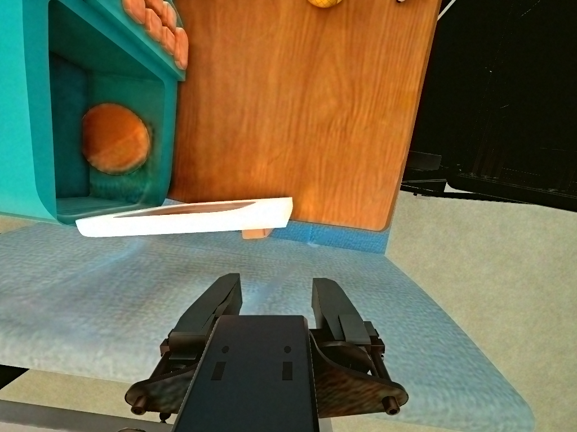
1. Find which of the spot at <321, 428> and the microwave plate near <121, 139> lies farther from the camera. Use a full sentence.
Ranking the spot at <321, 428> and the microwave plate near <121, 139> by depth, the farther comes out as the spot at <321, 428>.
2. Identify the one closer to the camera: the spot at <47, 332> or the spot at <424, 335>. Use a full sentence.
Between the spot at <47, 332> and the spot at <424, 335>, the one more in the foreground is the spot at <47, 332>.
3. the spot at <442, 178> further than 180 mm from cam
Yes
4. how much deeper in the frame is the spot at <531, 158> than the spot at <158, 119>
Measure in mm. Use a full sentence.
The depth gap between the spot at <158, 119> and the farther spot at <531, 158> is 79 mm.
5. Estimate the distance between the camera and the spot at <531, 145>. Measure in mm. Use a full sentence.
Measured from the camera, the spot at <531, 145> is 262 mm away.
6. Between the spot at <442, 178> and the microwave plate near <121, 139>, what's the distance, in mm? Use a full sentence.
The straight-line distance between the spot at <442, 178> and the microwave plate near <121, 139> is 505 mm.
